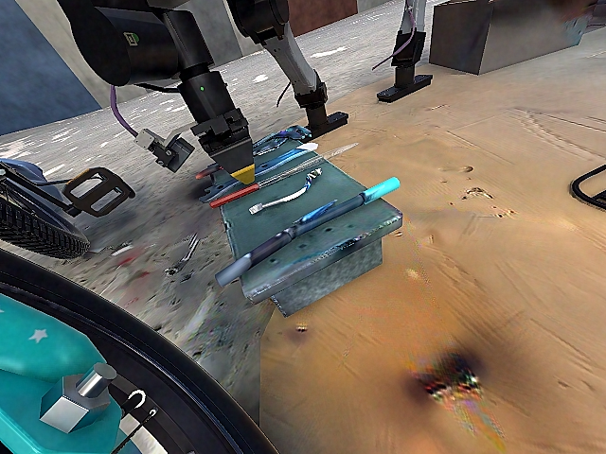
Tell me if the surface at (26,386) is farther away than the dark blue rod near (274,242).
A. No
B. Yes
A.
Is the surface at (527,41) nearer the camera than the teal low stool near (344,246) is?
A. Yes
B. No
B.
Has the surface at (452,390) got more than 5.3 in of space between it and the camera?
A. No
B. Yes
B.
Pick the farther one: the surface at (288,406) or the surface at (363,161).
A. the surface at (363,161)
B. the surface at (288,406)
A.
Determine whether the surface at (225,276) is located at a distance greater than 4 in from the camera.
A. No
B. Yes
B.
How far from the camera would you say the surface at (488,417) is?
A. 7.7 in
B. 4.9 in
A.
